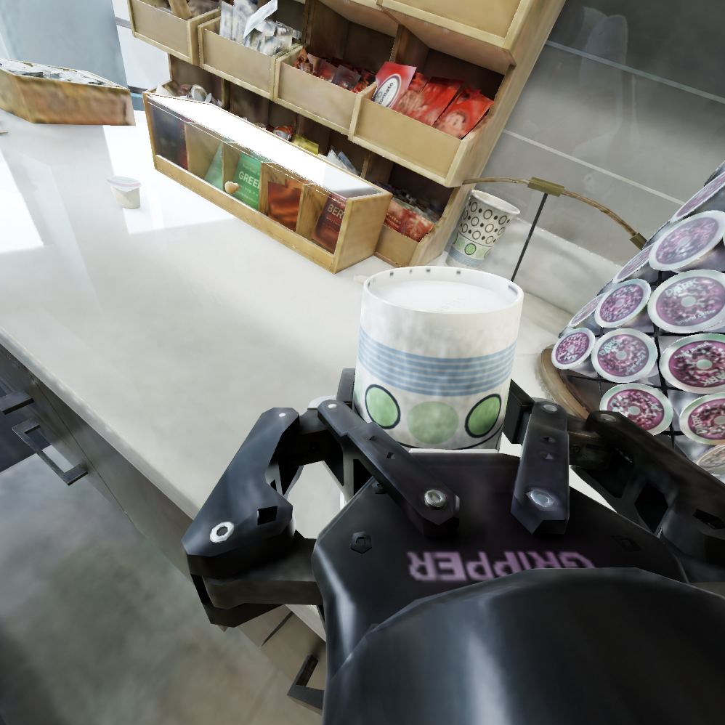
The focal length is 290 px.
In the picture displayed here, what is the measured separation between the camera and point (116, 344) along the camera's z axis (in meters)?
0.227

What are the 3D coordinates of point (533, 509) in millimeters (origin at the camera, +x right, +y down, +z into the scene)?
(40, 34, 68)

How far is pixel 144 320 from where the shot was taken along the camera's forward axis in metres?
0.251

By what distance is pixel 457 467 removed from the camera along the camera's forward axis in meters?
0.090

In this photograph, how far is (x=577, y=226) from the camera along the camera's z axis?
489 mm

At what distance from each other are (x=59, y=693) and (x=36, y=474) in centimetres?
53.7

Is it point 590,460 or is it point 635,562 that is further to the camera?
point 590,460

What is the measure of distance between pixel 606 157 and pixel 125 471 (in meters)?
0.800

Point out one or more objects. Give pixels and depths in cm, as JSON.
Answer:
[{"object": "wooden tea box", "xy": [323, 195], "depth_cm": 35.0}, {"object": "small wooden box", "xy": [79, 98], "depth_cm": 49.7}, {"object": "red packet", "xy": [474, 110], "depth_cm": 35.3}]

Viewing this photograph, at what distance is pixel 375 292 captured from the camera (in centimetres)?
13.0

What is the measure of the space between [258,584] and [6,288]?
12.76 inches

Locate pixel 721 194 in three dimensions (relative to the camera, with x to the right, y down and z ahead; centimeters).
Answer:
(28.9, -13.5, 23.0)

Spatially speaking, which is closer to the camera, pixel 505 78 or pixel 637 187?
pixel 505 78

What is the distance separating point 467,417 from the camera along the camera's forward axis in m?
0.108

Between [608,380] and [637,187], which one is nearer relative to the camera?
[608,380]

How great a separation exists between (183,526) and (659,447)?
0.436 m

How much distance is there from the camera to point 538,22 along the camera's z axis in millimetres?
320

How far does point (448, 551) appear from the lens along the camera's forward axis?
6.6 centimetres
